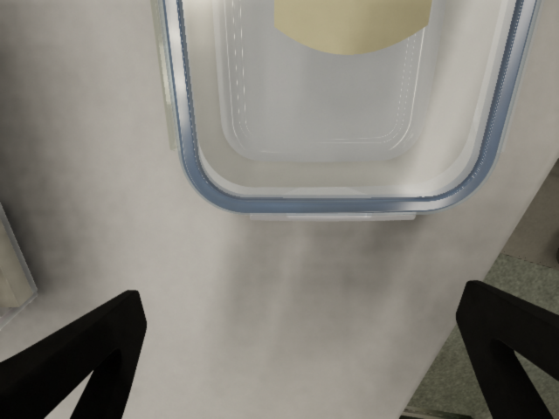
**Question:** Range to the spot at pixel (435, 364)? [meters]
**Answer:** I'd estimate 1.05 m.

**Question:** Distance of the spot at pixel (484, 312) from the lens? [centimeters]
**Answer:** The camera is 8 cm from the spot at pixel (484, 312).

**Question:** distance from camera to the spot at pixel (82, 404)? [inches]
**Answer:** 3 in from the camera.

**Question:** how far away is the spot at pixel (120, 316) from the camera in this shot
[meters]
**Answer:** Around 0.08 m.

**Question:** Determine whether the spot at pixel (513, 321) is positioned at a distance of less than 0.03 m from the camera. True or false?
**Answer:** false

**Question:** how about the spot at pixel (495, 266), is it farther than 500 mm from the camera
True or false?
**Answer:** true

